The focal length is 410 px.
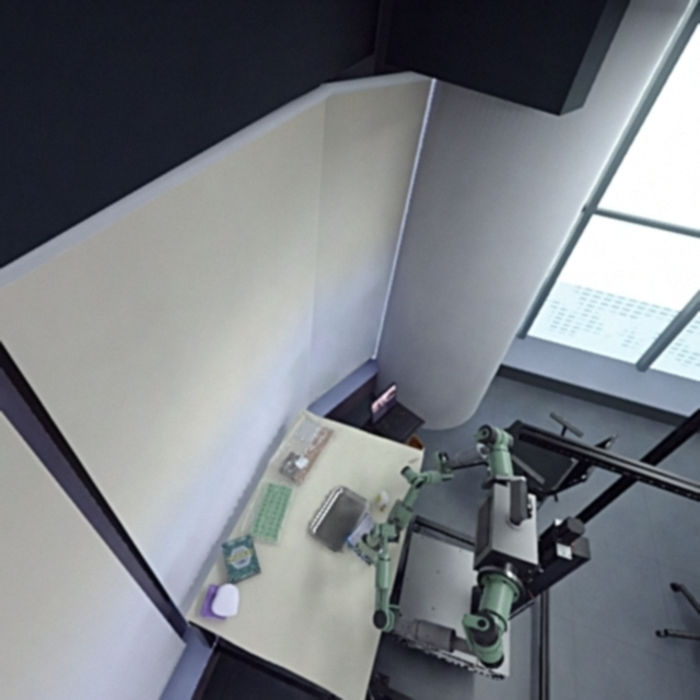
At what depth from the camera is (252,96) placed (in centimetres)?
112.3

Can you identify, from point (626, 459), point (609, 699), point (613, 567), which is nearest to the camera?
point (626, 459)

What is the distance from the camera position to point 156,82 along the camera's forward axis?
2.573 feet

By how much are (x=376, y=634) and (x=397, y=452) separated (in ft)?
2.96

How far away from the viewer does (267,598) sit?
178.9 cm

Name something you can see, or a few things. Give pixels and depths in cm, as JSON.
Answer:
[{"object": "metal tray", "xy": [339, 518], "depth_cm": 207.0}, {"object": "laptop", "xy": [394, 418], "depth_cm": 283.9}, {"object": "clear plastic bag", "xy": [306, 444], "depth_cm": 230.4}]

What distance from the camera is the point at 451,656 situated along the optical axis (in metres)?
2.05

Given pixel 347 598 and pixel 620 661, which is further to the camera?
pixel 620 661

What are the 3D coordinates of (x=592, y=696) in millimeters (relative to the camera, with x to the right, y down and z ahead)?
(1335, 1907, 2278)

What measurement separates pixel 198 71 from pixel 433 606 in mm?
2456

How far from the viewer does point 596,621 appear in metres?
2.54

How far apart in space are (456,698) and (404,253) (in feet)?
8.38

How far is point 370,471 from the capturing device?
2276 mm

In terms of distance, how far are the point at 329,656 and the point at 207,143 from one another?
1.88 meters

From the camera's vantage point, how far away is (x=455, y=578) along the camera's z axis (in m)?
2.29

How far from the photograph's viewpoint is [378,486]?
2221 millimetres

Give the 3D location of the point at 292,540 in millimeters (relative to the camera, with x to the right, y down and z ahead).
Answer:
(-274, 910, 1972)

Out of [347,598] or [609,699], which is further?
[609,699]
